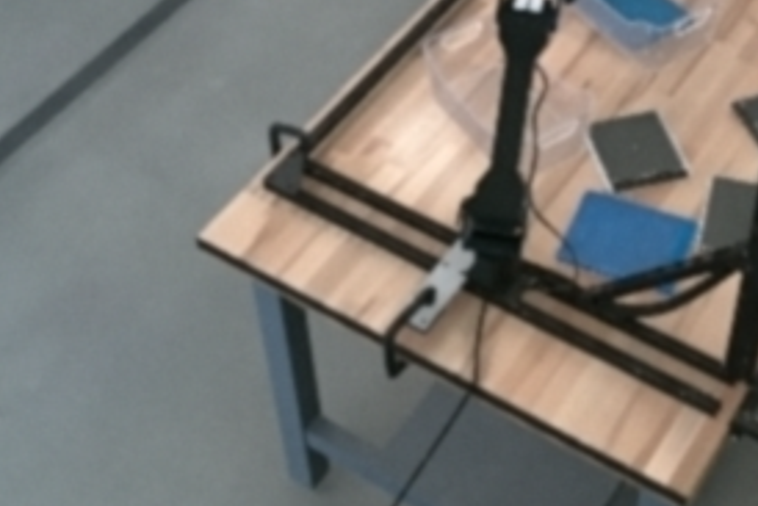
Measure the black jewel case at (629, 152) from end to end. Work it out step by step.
Real size ≈ 12.6 cm
Edges: (595, 160), (674, 142)
Apparent size = sqrt((674 - 595)^2 + (160 - 142)^2) = 81 px
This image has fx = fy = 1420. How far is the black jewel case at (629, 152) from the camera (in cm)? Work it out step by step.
Distance from the camera = focal length * real size / apparent size = 1420 * 12.6 / 81 = 220.9 cm
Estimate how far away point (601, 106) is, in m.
2.215
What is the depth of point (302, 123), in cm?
324.8
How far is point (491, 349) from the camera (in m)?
1.897
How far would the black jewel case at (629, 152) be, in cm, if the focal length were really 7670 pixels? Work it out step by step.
Distance from the camera = focal length * real size / apparent size = 7670 * 12.6 / 81 = 1193.1 cm
